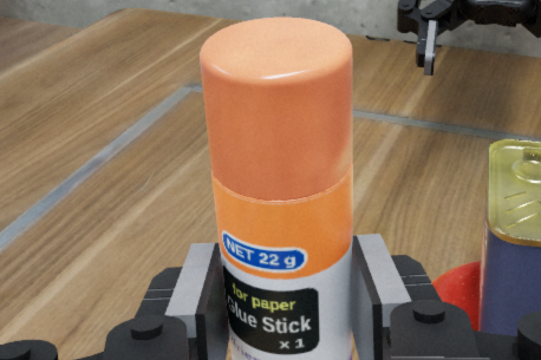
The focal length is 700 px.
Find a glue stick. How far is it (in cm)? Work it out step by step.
Location: (293, 252)
Edge pixels: (223, 279), (352, 279)
Span in pixels = 352 - 223 = 129 px
Real span ≈ 2.6 cm
Distance = focal length · real span / span in pixels = 700 · 2.6 / 129 = 14.1 cm
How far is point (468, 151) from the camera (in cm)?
70.0
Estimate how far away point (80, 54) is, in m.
0.946
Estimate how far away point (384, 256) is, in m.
0.135
